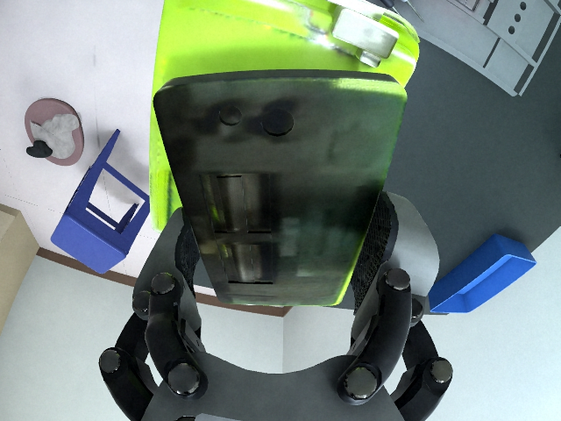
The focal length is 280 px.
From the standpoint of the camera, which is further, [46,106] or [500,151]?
[46,106]

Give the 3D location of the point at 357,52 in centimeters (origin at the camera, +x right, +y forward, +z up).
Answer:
(3.1, 9.8, 6.4)

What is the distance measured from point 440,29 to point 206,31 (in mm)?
186

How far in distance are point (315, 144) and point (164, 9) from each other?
0.083 meters

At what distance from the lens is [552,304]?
0.349 meters

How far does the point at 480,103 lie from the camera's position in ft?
0.681

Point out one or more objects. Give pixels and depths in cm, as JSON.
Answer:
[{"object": "flat rectangular case", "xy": [302, 167], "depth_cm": 9.5}, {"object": "parts tray", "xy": [507, 253], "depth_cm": 31.5}, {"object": "blue stool", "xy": [92, 244], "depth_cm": 82.0}]

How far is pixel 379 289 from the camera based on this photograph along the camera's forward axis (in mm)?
77

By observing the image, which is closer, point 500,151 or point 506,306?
point 500,151

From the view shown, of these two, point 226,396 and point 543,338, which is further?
point 543,338

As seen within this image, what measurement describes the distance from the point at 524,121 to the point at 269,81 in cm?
30.9

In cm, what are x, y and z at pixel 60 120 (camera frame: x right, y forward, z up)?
(-93.3, 89.1, 38.2)

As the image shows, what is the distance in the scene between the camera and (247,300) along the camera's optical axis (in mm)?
167

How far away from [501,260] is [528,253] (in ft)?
0.202

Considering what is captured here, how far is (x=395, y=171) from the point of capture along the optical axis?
275 mm

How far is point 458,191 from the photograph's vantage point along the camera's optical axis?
0.291 m

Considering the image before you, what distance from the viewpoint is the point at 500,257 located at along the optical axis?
12.65 inches

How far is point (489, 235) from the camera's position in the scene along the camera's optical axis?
0.353m
